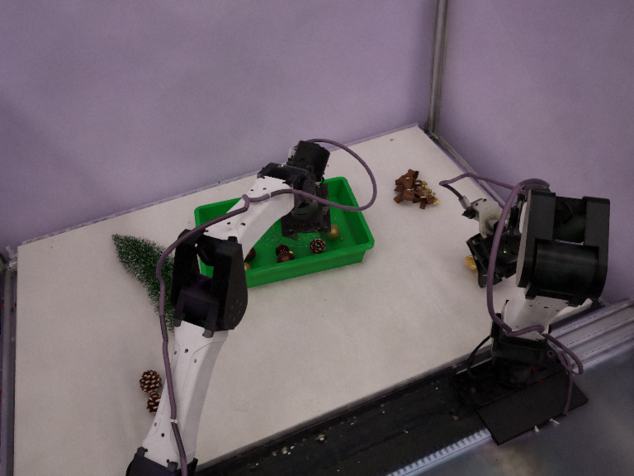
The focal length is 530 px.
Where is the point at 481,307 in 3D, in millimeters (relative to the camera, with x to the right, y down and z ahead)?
(332, 140, 1064)

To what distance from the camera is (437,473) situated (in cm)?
84.1

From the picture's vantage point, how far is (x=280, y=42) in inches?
48.35

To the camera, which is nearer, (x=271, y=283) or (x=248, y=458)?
(x=248, y=458)

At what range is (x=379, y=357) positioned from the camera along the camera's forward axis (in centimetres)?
100.1

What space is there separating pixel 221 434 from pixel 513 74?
0.953 metres

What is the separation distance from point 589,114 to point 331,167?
2.088 ft

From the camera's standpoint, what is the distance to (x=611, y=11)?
0.883 metres

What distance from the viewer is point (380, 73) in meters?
1.389

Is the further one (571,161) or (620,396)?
(571,161)

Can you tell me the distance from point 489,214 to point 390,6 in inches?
23.23

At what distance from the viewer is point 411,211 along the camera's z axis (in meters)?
1.277

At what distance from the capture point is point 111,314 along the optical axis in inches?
44.12

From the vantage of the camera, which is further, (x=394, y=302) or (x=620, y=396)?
(x=394, y=302)

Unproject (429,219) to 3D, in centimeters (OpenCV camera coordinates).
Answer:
(26.7, -4.4, 125.3)

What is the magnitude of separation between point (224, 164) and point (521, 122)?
2.413ft

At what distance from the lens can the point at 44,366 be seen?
3.416 ft
